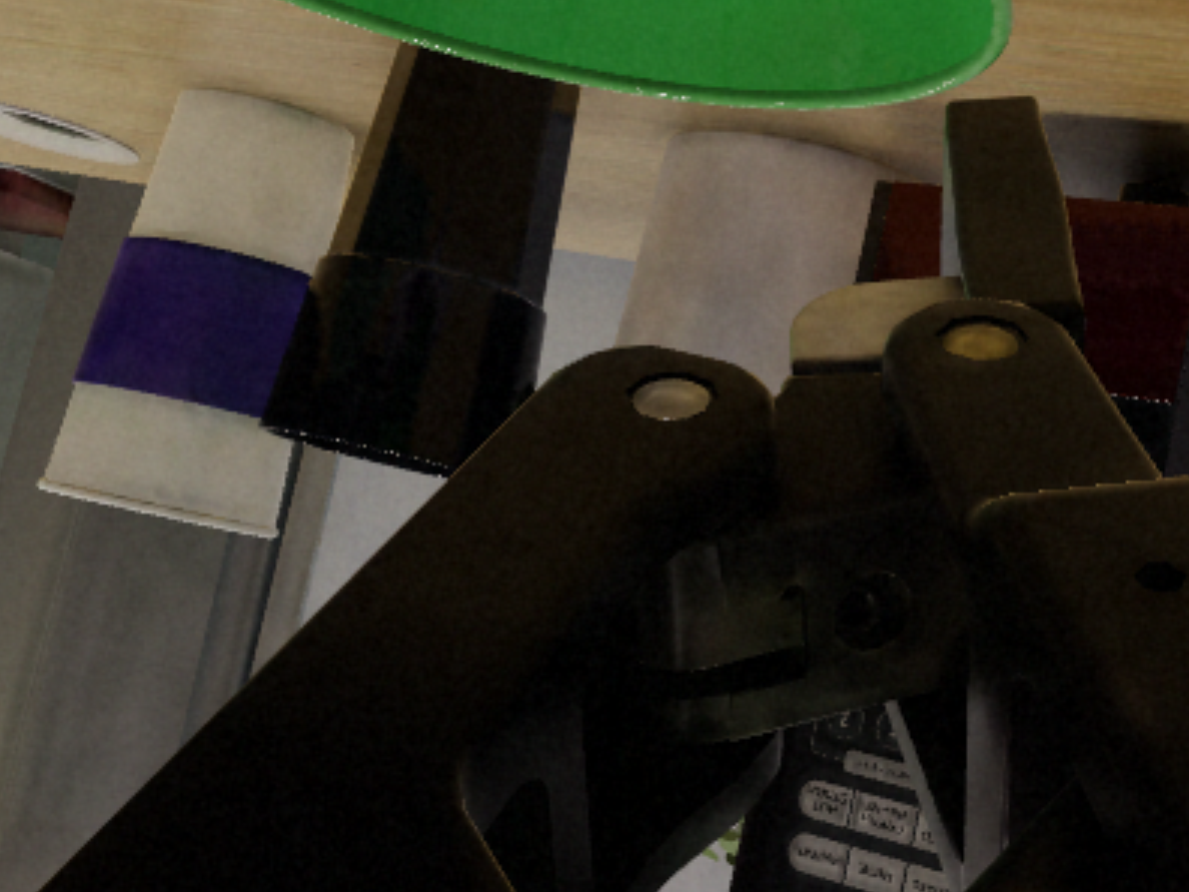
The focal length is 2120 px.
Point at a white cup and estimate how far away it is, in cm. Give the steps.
Pixel: (202, 316)
Edges: (156, 516), (248, 93)
Apparent size = √((248 - 156)² + (516 - 93)²) = 433 px
Actual size ≈ 16.0 cm
Distance from the camera = focal length · actual size / apparent size = 2120 · 16.0 / 433 = 78.3 cm
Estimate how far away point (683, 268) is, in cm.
67.4
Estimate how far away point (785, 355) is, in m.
0.659
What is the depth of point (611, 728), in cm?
13.0
